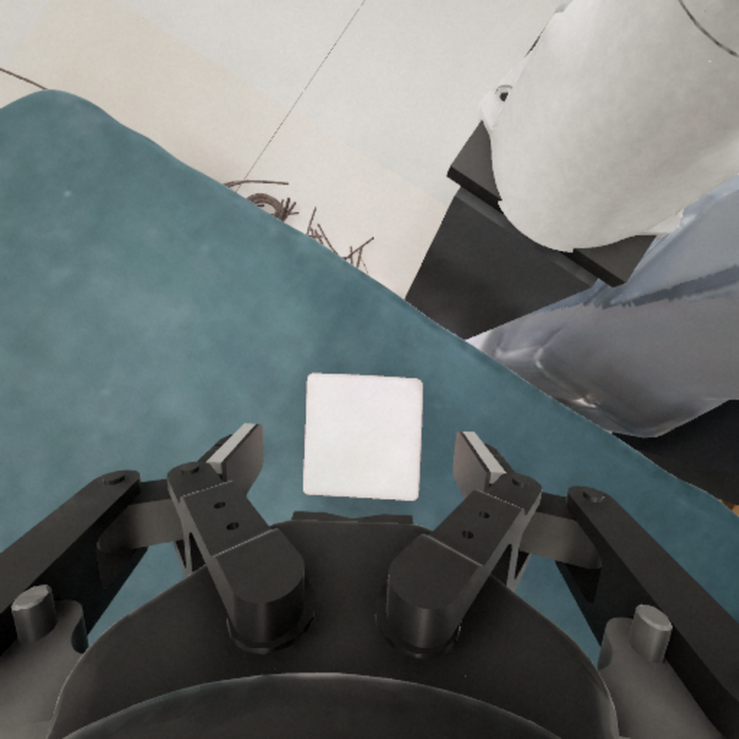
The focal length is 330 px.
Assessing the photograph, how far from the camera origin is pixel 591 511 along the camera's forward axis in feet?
0.288

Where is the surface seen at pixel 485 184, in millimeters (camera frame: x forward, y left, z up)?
(265, -94, 150)

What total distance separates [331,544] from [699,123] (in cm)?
24.5

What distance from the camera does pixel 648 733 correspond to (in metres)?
0.048

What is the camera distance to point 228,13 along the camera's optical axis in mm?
1049

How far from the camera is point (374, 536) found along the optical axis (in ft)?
0.252

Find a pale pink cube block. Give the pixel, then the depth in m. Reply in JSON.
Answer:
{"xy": [367, 430], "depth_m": 0.198}

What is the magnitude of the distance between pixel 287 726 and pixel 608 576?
3.31 inches

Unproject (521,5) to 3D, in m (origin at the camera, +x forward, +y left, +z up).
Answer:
(1.067, -0.495, 1.185)

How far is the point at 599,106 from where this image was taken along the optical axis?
0.177m

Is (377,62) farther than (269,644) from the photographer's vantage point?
Yes

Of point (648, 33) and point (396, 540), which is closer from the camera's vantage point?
point (396, 540)

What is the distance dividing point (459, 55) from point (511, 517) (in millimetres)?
1456

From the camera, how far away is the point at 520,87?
0.224 m

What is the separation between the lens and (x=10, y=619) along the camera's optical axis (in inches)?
2.21

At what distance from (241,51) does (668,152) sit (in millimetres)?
1371

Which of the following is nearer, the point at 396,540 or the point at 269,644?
the point at 269,644

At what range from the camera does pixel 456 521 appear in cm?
7.4
